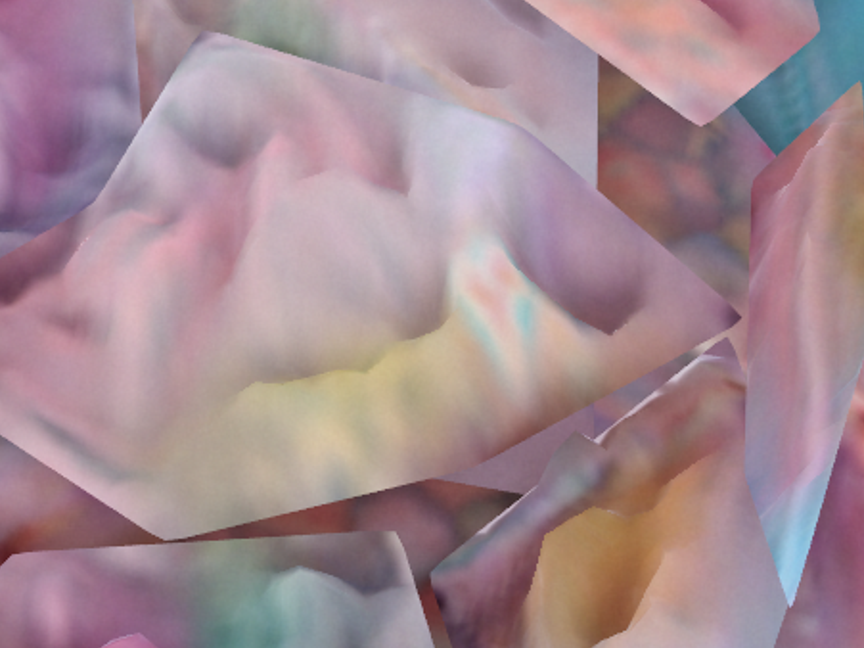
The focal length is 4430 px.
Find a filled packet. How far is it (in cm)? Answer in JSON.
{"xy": [432, 286], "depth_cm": 45.1}
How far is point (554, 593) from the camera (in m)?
0.44
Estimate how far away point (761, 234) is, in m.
0.45
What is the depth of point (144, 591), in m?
0.44
